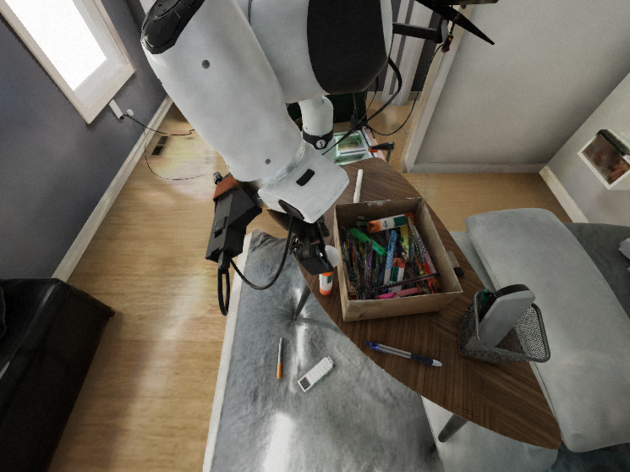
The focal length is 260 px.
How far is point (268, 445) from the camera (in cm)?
80.7
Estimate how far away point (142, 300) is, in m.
1.581
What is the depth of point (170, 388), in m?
1.316
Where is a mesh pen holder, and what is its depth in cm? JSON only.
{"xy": [482, 353], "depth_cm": 42.2}
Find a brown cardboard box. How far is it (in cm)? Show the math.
Pixel: (427, 233)
Edge pixels: (391, 199), (404, 314)
Apparent size = sqrt((404 - 391)^2 + (314 - 199)^2) = 116 px
Actual size ≈ 25.0 cm
Depth = focal length * actual size / apparent size = 260 * 25.0 / 116 = 56.0 cm
